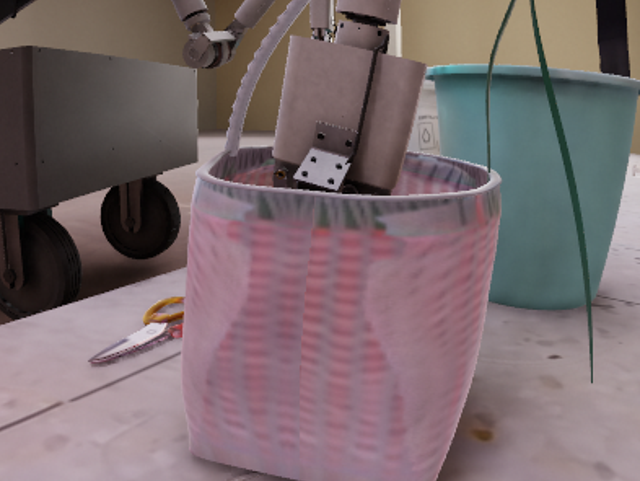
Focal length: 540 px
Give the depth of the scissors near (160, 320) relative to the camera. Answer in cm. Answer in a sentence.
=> The camera sees the scissors near (160, 320) at a depth of 57.0 centimeters.
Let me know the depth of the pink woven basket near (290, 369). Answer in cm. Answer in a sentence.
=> From the viewpoint of this photo, the pink woven basket near (290, 369) is 30.5 centimeters away.
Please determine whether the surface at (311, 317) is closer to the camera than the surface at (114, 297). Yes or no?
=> Yes.
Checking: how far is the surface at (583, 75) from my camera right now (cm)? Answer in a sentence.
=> The camera sees the surface at (583, 75) at a depth of 55.7 centimeters.
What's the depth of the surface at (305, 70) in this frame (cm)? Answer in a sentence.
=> Looking through the camera, the surface at (305, 70) is about 32.5 centimeters away.
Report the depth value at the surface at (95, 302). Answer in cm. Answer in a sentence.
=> The image puts the surface at (95, 302) at a depth of 63.2 centimeters.
